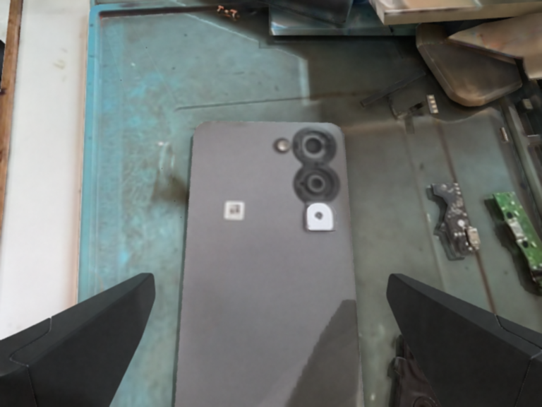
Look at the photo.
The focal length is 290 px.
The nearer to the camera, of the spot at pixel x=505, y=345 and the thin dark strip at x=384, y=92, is the spot at pixel x=505, y=345.
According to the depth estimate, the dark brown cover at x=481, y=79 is 5.8 in from the camera.
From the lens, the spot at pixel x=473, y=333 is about 2.8 in away.
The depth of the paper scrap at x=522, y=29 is 5.4 in.
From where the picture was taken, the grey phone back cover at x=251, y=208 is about 5.1 in away.
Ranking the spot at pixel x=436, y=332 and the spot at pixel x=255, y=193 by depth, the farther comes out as the spot at pixel x=255, y=193.
